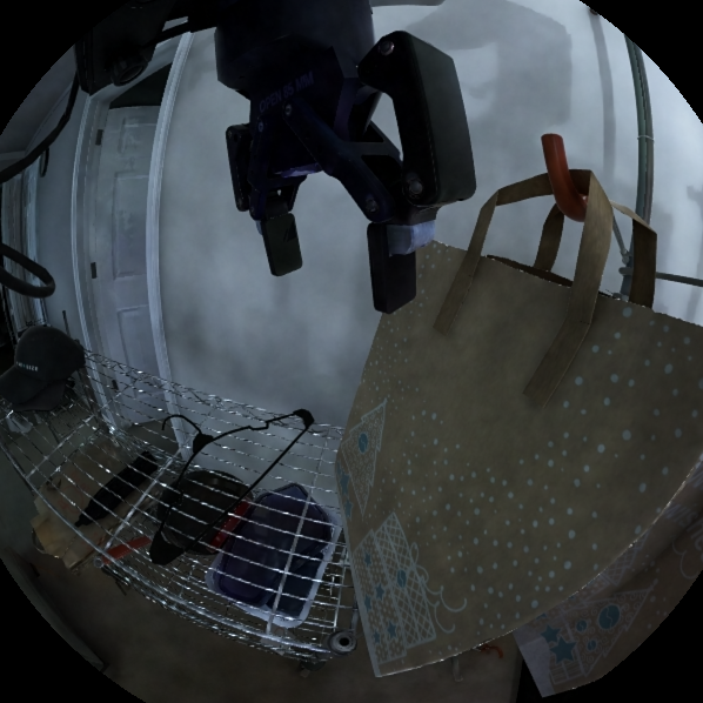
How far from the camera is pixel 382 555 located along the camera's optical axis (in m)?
0.22

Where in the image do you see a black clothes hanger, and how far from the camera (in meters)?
(160, 546), 0.245 meters

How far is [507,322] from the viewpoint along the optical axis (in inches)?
7.05

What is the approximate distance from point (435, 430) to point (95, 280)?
5.880ft

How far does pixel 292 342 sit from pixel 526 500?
0.60m

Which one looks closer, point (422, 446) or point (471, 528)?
point (471, 528)

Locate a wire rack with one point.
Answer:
(337, 649)

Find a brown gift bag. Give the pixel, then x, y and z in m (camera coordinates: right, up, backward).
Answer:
(544, 388), at (0.110, -0.022, -0.135)

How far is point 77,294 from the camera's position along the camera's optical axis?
102.6 centimetres

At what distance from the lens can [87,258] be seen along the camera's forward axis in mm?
995

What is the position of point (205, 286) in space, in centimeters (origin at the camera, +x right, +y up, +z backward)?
(-40.0, 17.6, -69.2)

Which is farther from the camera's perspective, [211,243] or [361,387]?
[211,243]

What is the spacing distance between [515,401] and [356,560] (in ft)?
0.82

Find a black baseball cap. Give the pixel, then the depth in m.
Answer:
(49, 356), 0.381 m

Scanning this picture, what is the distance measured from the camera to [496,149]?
37.5 centimetres

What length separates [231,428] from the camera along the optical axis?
0.88 metres

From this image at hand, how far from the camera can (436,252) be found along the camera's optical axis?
24.7 cm

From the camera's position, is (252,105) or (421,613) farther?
(421,613)

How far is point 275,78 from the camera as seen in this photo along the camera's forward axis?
0.08 metres

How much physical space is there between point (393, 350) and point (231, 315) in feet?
1.81

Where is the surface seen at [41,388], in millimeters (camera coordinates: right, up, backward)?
(-690, -87, -357)

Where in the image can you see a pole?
(643, 209)
